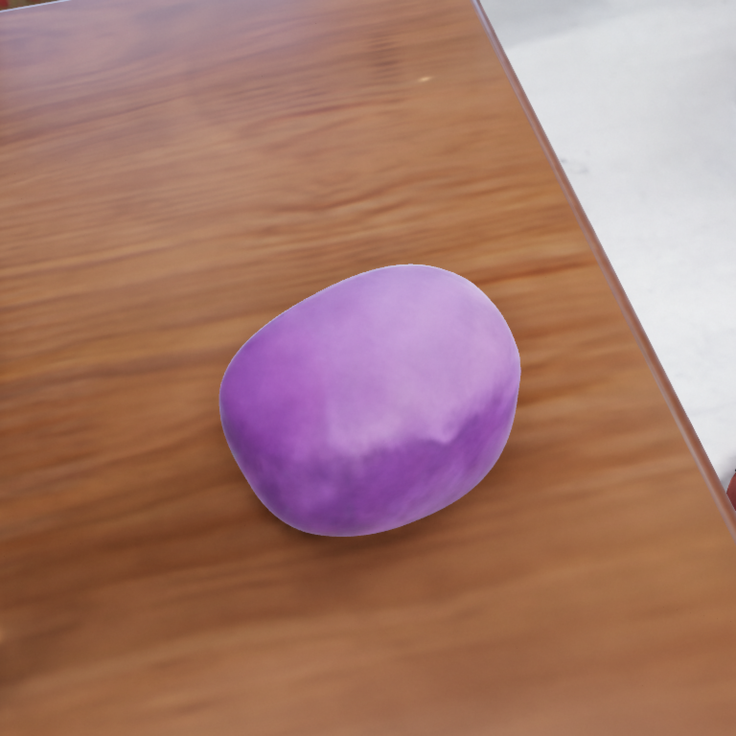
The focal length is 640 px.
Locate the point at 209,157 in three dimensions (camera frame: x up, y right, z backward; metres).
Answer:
(0.076, -0.057, -0.233)

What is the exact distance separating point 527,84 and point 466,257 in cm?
129.8

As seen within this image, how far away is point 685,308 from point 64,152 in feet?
3.413

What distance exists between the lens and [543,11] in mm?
1456

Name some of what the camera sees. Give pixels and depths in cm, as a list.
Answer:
- purple rounded toy (364,414): 12.2 cm

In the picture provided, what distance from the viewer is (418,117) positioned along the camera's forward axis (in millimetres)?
238

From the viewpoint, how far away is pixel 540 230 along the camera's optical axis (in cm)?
21.0

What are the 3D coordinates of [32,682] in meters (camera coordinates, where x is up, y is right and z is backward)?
(-0.074, -0.079, -0.152)

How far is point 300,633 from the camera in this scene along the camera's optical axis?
15.5cm

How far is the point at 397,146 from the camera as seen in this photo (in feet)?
0.759

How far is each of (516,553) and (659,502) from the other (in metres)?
0.040

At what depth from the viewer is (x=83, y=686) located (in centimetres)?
15.1

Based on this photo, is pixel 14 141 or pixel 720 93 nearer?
pixel 14 141

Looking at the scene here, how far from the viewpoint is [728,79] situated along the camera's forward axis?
4.328 feet

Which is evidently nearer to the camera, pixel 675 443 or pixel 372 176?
pixel 675 443

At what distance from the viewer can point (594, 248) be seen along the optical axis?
0.205 metres

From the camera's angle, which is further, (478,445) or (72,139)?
(72,139)

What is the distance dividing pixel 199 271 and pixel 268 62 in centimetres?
10.4
